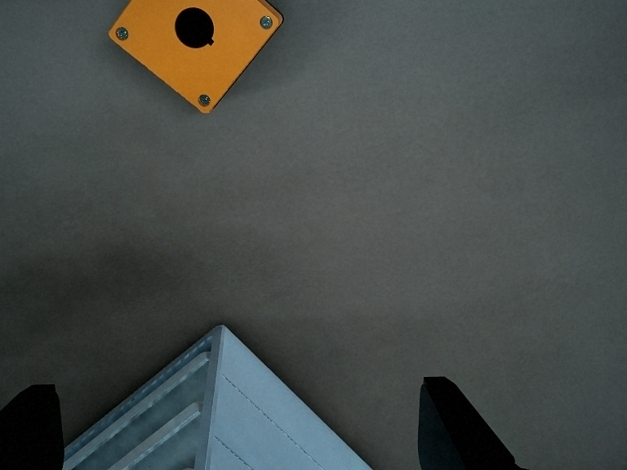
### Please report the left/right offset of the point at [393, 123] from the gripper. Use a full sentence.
The sideways correction needed to align the end effector with the point at [393, 123] is 0.095 m to the right.

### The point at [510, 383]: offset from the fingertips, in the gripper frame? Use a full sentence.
It's 0.214 m to the right, 0.176 m down and 0.342 m forward.

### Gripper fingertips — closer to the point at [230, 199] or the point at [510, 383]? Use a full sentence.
The jaws are nearer to one of the point at [230, 199] and the point at [510, 383], namely the point at [230, 199].

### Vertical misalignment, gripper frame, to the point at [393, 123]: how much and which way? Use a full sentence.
For the arm to point straight at the point at [393, 123], its up/down shift in the gripper's own frame is 0.056 m up.

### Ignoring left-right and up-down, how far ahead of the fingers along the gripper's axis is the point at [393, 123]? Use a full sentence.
The forward distance from the fingertips along the gripper's axis to the point at [393, 123] is 0.305 m.

